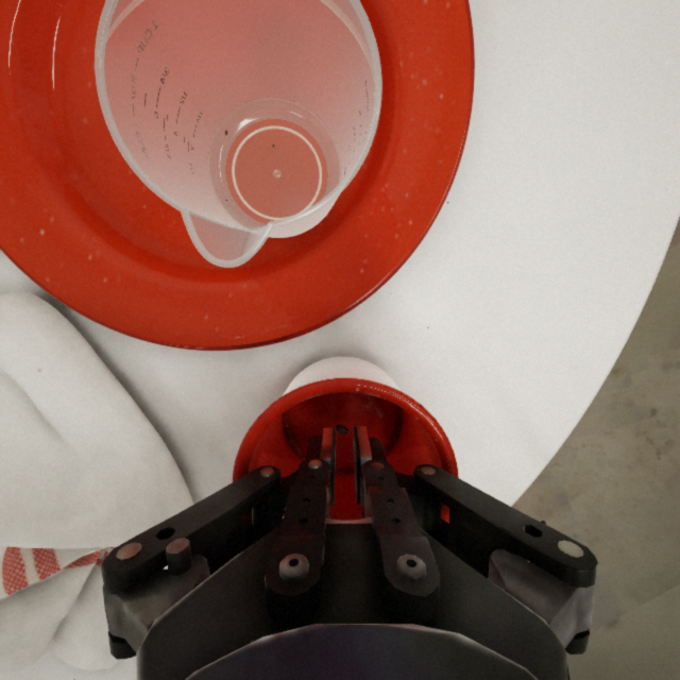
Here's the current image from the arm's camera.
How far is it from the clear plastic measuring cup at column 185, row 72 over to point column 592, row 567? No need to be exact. About 21 centimetres apart.
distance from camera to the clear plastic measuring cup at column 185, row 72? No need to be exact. It's 13 centimetres away.
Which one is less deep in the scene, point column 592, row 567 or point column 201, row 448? Going with point column 592, row 567.
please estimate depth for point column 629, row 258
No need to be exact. Roughly 20 centimetres from the viewpoint.
